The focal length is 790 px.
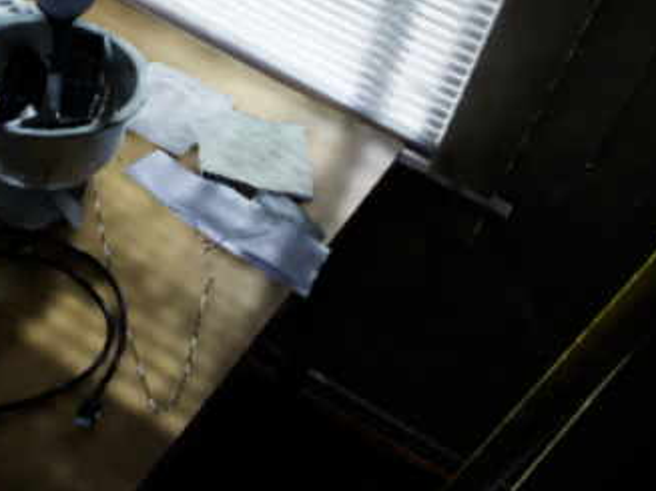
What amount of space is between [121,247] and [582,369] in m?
0.648

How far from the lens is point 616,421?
148.8 centimetres

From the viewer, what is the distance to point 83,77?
1.044 meters

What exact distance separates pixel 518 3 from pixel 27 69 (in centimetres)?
68.5

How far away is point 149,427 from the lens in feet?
2.786

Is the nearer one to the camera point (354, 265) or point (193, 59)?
point (193, 59)

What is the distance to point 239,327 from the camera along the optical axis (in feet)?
3.186

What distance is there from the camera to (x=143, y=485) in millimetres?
820

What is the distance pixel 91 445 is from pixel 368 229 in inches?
31.45

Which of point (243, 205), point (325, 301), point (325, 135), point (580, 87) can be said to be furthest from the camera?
point (325, 301)

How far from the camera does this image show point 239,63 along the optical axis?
137.0 centimetres

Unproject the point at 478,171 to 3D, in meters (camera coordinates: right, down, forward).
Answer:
(0.247, -0.122, 1.307)

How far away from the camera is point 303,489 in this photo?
5.465ft

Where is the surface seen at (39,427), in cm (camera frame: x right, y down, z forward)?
(-29.9, 18.8, 81.8)

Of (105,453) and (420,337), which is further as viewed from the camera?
(420,337)

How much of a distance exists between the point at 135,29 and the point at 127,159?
1.156 feet

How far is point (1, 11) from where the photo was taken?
4.000 ft
